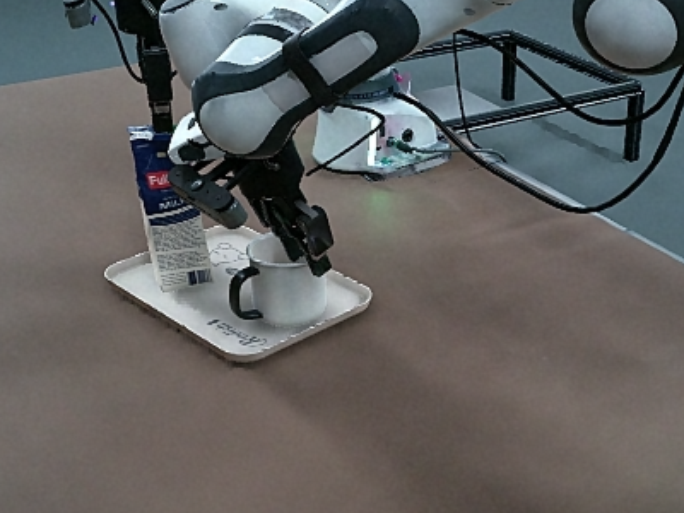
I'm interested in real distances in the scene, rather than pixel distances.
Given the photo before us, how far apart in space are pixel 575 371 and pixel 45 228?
0.794 m

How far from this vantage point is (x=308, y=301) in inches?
54.49

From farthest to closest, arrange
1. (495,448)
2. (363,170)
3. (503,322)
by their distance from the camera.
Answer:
(363,170) > (503,322) > (495,448)

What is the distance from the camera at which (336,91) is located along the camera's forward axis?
1.011 metres

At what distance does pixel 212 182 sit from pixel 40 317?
1.166 ft

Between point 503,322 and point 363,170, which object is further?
point 363,170

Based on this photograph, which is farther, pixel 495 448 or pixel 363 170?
pixel 363 170

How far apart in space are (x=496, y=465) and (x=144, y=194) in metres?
0.554

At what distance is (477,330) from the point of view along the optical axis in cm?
138.9

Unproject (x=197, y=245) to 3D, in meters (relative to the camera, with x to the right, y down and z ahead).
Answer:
(-0.181, -0.014, 1.479)

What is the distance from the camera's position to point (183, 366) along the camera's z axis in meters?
1.337

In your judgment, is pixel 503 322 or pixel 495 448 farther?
pixel 503 322

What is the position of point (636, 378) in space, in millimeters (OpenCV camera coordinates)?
(327, 136, 1286)

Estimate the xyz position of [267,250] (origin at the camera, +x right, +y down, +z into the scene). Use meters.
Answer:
(-0.090, -0.007, 1.432)

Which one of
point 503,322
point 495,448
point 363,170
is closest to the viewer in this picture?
point 495,448

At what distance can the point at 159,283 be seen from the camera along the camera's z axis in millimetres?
1488

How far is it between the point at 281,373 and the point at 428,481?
9.92 inches

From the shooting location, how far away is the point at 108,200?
1758 millimetres

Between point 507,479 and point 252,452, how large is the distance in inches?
10.11

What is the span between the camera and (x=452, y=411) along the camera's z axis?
1.241m

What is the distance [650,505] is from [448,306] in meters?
0.421

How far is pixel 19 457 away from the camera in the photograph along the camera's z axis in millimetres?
1193

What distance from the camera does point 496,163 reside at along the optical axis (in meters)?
1.861
